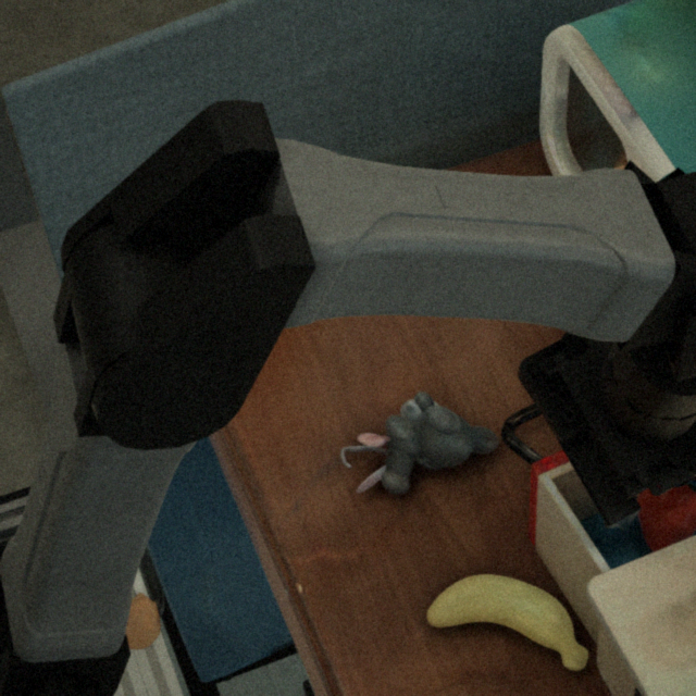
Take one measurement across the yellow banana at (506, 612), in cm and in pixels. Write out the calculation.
Real span ≈ 8.1 cm
Endpoints: (442, 592), (574, 634)
Span in the image = √((574 - 442)² + (634 - 592)²) = 139 px
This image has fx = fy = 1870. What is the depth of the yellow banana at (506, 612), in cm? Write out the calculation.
Depth = focal length × real span / span in the image = 1870 × 8.1 / 139 = 109.0 cm
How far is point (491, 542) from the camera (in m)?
1.16
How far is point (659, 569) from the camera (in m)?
1.02
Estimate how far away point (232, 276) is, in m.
0.72
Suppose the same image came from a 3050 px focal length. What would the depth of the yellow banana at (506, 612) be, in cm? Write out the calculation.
Depth = focal length × real span / span in the image = 3050 × 8.1 / 139 = 177.7 cm
